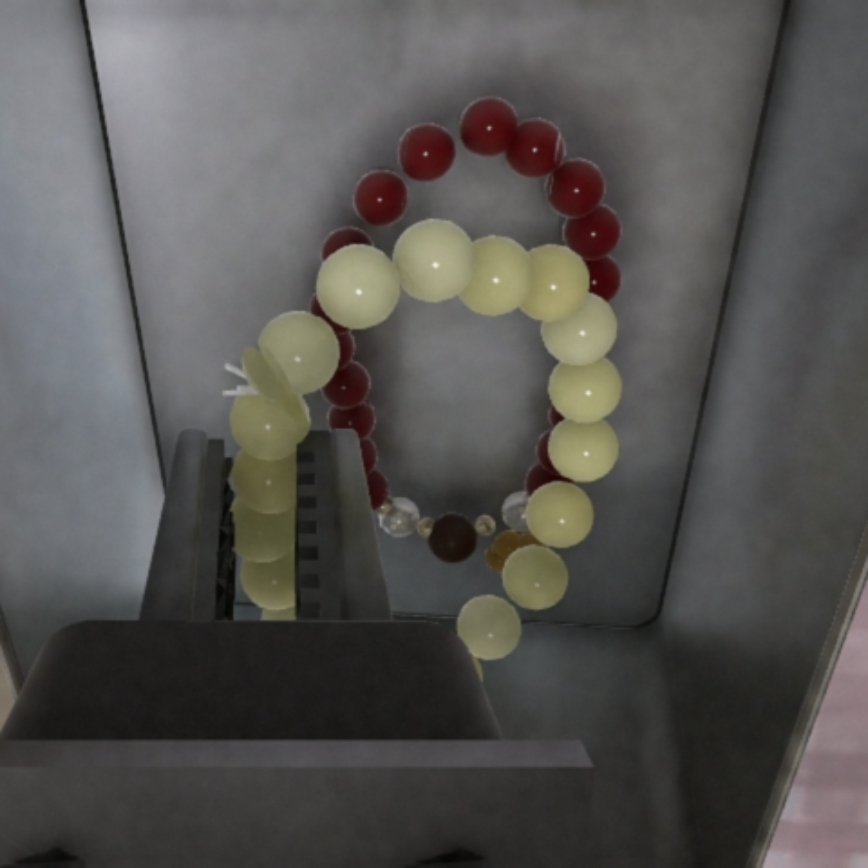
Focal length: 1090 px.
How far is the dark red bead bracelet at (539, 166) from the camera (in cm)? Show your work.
True size ~ 2.9 cm
Edges: (480, 97), (611, 251)
Size in the image = sqrt((611 - 480)**2 + (251 - 97)**2) = 202 px
Distance from the camera = focal length * true size / size in the image = 1090 * 2.9 / 202 = 15.6 cm
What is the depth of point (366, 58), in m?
0.15
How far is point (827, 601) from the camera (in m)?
0.12
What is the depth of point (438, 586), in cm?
21.2
